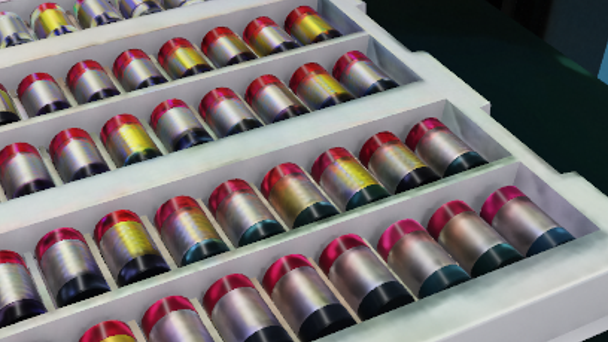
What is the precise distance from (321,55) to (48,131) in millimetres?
130

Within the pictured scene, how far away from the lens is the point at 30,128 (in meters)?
0.361

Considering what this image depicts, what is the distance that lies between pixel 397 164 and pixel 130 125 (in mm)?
110

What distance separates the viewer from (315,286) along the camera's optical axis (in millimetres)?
297

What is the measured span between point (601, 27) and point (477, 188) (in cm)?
69.6

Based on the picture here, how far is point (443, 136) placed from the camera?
0.366 meters

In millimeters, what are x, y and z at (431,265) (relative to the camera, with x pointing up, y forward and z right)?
(-32, 308, 43)

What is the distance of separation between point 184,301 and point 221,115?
0.108m

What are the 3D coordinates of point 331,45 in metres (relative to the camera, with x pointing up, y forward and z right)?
(0.058, 0.417, 0.012)

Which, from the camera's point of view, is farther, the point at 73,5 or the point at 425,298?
the point at 73,5

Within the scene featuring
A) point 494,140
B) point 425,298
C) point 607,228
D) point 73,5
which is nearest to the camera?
point 425,298

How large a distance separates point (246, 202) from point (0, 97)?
0.129 metres

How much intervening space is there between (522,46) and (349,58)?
10.6 cm

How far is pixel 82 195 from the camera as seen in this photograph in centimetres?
32.6

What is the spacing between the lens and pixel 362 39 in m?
0.424

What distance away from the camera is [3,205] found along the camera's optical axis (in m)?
0.320

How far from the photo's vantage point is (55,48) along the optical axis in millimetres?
407

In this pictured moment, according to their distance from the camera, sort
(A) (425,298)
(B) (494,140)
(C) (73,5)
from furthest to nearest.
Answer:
(C) (73,5) → (B) (494,140) → (A) (425,298)

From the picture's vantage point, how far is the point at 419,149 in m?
0.369

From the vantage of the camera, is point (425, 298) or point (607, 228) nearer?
point (425, 298)

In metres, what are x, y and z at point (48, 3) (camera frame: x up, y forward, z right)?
(0.084, 0.444, -0.128)

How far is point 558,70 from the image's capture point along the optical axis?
449 mm
